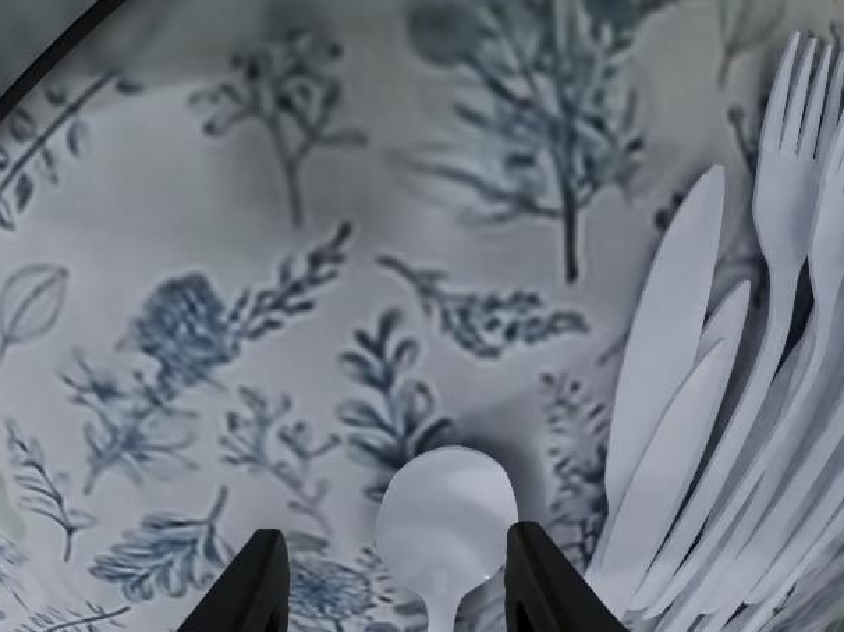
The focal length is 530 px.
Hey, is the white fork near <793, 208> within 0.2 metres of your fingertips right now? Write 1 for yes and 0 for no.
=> 1
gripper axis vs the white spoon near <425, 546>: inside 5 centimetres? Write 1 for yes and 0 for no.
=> 1
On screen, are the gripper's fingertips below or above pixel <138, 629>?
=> above
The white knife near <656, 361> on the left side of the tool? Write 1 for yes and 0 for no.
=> 0
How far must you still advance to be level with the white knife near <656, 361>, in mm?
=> approximately 22 millimetres
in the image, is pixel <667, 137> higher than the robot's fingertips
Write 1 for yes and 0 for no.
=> 1
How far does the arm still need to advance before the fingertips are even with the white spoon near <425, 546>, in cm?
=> approximately 1.6 centimetres
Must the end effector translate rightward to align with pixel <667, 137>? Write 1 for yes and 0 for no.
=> 1
